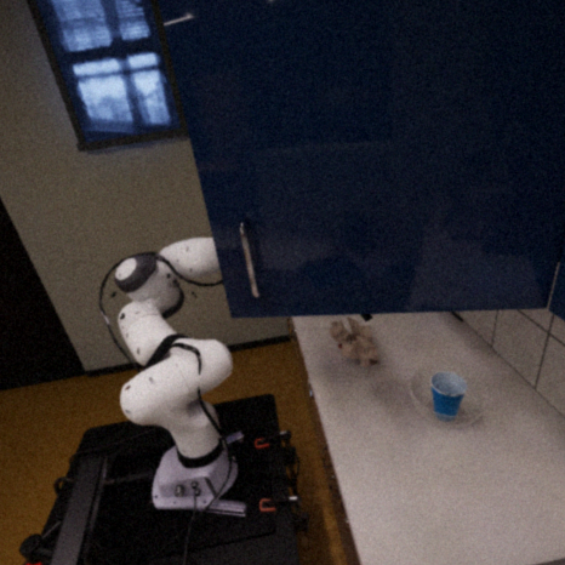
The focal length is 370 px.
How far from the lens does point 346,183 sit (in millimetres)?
439

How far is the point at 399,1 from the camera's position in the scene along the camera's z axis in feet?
1.149

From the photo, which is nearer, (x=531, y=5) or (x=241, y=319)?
(x=531, y=5)

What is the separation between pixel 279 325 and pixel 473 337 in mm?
1635

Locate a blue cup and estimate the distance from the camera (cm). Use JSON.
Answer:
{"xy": [441, 388], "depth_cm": 103.8}

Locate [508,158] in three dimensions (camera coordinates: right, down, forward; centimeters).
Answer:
(24.6, -13.6, 40.2)

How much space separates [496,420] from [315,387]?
512mm

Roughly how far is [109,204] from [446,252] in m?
2.215

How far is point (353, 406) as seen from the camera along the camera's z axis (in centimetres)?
110.5

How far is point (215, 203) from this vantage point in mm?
473

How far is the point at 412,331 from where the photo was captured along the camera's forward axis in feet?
4.547

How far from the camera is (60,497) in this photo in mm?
1018

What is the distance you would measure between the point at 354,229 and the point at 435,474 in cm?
73.5

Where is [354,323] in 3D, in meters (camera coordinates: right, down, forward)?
(0.272, 0.153, 1.390)

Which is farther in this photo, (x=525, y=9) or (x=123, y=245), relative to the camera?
(x=123, y=245)

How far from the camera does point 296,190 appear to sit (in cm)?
45.1

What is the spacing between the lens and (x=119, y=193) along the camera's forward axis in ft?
7.249

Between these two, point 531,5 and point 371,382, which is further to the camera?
point 371,382

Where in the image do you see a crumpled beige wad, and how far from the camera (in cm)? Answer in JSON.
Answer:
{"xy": [358, 349], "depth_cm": 127.6}
